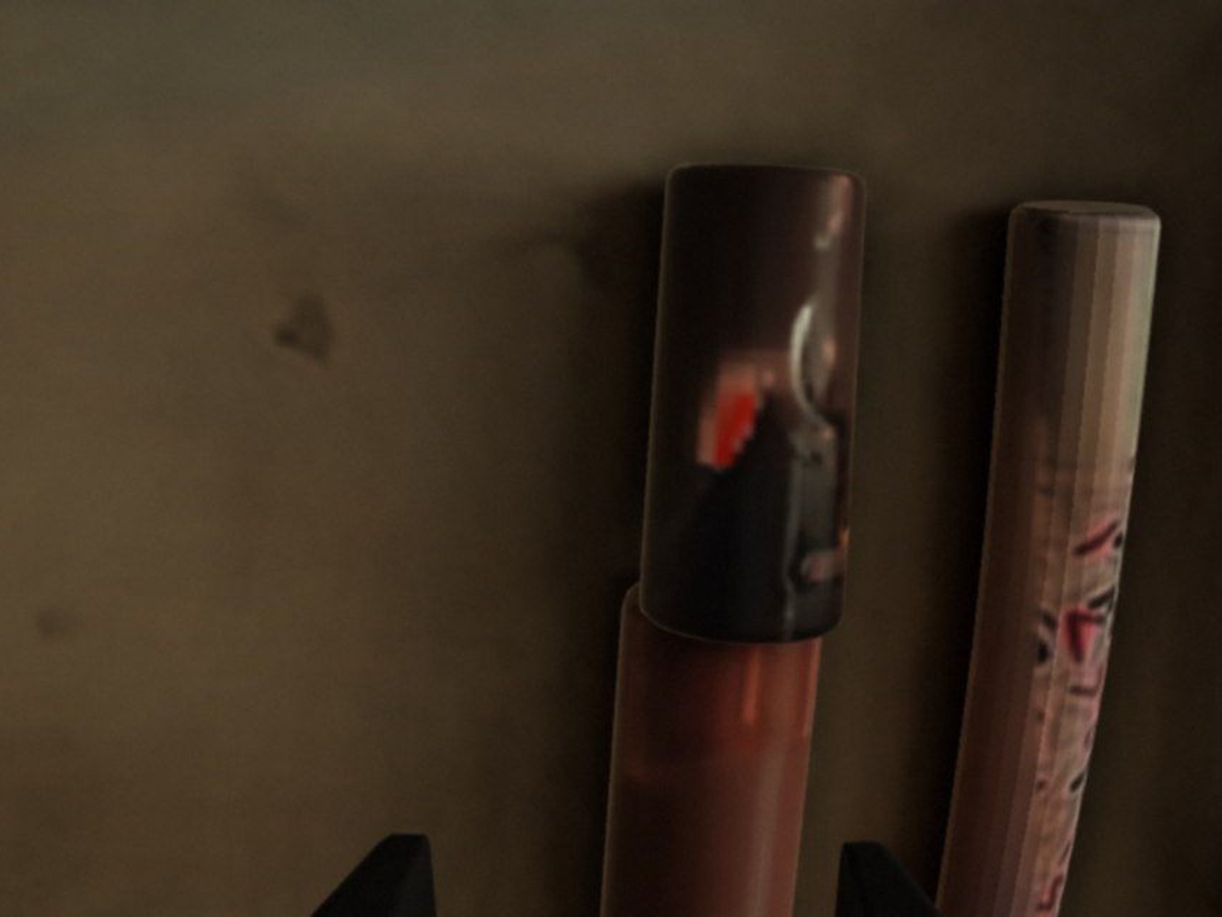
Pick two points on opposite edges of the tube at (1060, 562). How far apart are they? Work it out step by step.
True size ≈ 1.3 cm
Edge pixels: (983, 554), (1121, 569)
Size in the image = sqrt((1121 - 983)^2 + (569 - 554)^2) = 139 px
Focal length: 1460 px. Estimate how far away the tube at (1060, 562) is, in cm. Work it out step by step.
Distance = focal length * true size / size in the image = 1460 * 1.3 / 139 = 13.7 cm
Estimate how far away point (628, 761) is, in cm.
14.2
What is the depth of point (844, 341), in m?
0.129
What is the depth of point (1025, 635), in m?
0.144
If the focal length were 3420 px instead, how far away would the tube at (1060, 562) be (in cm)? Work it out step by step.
Distance = focal length * true size / size in the image = 3420 * 1.3 / 139 = 32.0 cm
